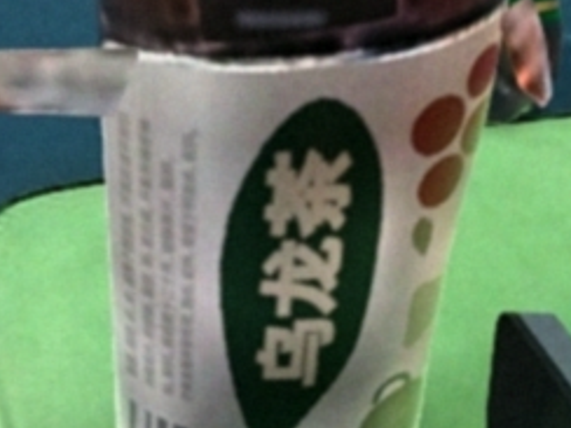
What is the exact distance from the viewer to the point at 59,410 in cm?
25.5

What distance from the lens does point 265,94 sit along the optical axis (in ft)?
0.459

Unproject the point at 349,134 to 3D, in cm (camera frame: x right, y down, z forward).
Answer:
(0.9, -1.1, 14.4)

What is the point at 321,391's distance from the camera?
175 mm

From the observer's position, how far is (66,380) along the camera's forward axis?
264 millimetres

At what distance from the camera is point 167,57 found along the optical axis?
143 millimetres

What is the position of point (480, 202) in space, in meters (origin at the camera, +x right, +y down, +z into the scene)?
(0.066, -0.004, 0.349)

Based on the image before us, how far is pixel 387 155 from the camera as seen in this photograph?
149 millimetres

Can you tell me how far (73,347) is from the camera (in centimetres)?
27.5

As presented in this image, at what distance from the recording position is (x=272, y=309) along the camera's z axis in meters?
0.163

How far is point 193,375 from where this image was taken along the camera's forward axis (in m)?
0.176
